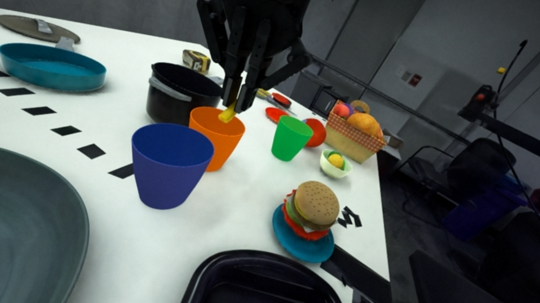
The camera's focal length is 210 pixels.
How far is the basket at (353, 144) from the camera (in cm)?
59.9
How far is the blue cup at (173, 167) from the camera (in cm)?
24.8
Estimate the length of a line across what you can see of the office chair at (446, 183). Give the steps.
Real size: about 98.8 cm
Endpoints: (399, 223), (496, 142)
Apparent size = sqrt((496 - 399)^2 + (223 - 142)^2) = 126 px
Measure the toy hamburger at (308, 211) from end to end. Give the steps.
Real size: about 7.7 cm
Endpoints: (291, 227), (332, 192)
Apparent size = sqrt((332 - 291)^2 + (227 - 192)^2) = 54 px
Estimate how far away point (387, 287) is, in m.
0.299
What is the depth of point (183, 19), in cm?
127.1
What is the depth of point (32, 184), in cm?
18.5
